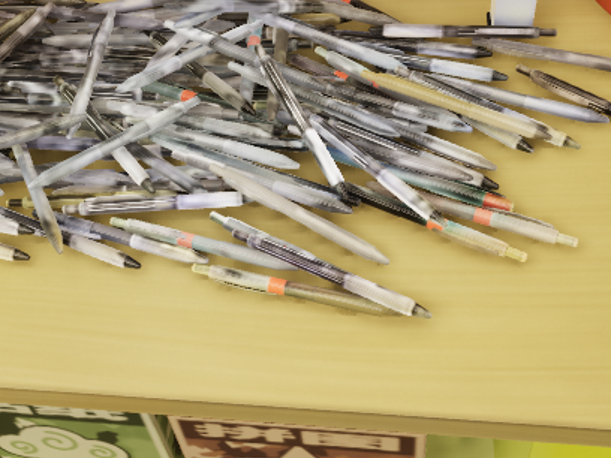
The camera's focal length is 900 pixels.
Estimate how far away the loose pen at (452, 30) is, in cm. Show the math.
True size ≈ 14.4 cm
Edge pixels: (368, 29), (557, 32)
Size in pixels = √((557 − 368)² + (32 − 29)²) = 189 px
Depth = focal length × true size / size in pixels = 900 × 14.4 / 189 = 68.6 cm
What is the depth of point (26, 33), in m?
0.778
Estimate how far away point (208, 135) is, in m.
0.672
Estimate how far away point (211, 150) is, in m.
0.669
